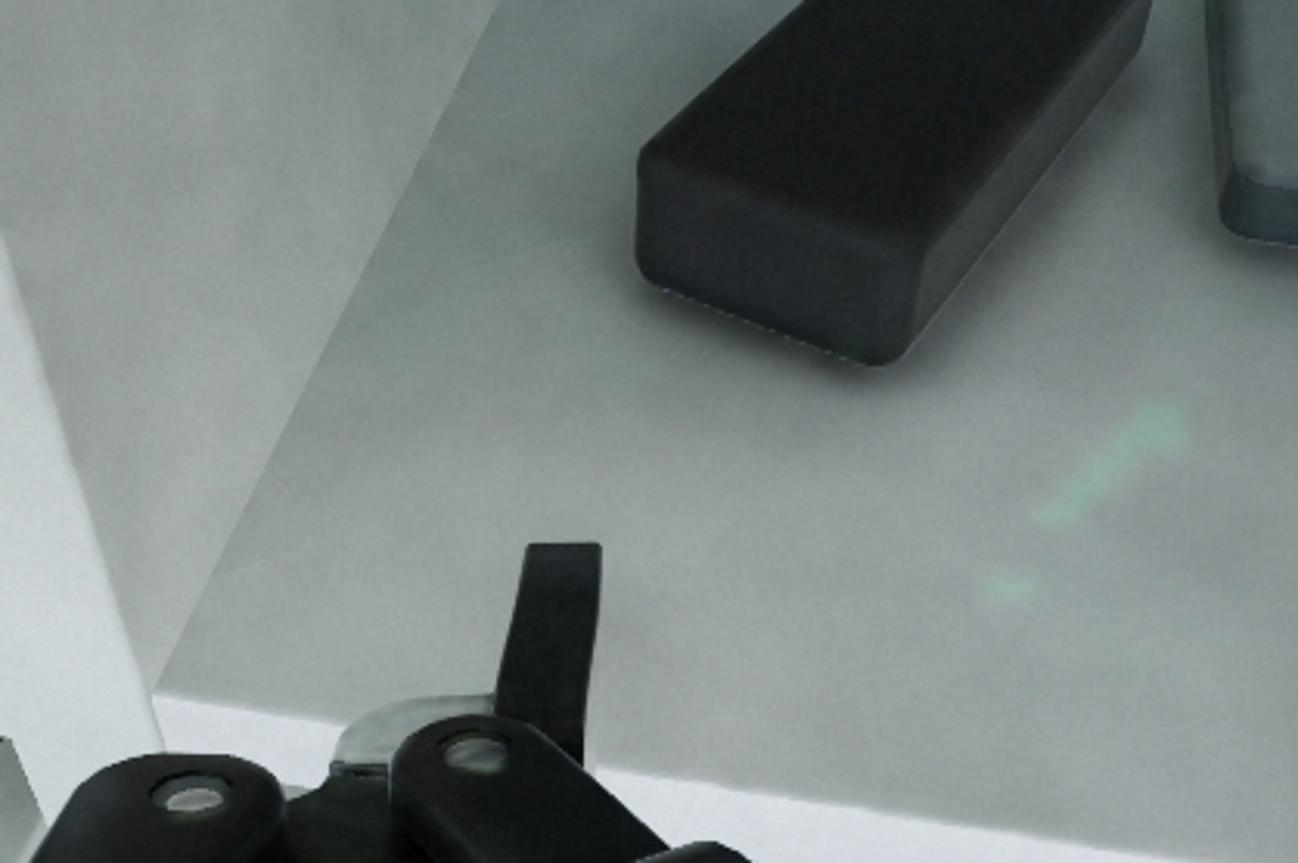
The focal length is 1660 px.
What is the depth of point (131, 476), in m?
0.183
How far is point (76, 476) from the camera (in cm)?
16.9
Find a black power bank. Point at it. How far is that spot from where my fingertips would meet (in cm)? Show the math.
Where the fingertips would meet: at (968, 606), depth ≈ 17.0 cm
Black power bank: at (846, 91), depth ≈ 24.8 cm
Ahead = object depth - fingertip depth = 24.8 - 17.0 = 7.8 cm
Right of the fingertips ≈ -0.3 cm
Down from the fingertips ≈ -7.1 cm
Distance = √(ahead² + right² + down²) = √(7.8² + (-0.3)² + (-7.1)²) = 10.6 cm
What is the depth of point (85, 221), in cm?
16.3
